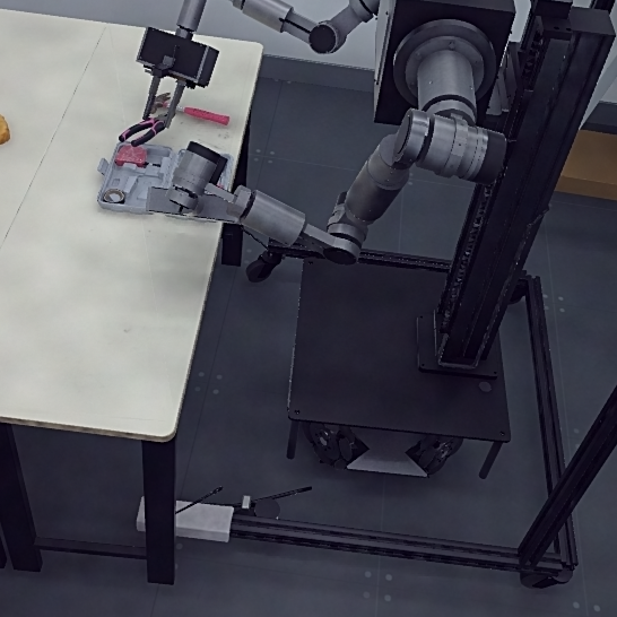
Taking depth into account, what's the distance between point (353, 93) and point (310, 66)? (in meters) Reply in plain English.
Answer: Straight line: 0.2 metres.
Who is nearer to the camera, point (611, 295) or point (353, 93)? Reply in plain English.
Answer: Point (611, 295), by the look of it.
For the log: distance between point (327, 27) and point (611, 295)? (in meters) Reply in plain English.
Answer: Around 1.4 metres.
Point (310, 66) is how far from the camera? (in meters) Reply in plain English.
Answer: Roughly 3.3 metres.
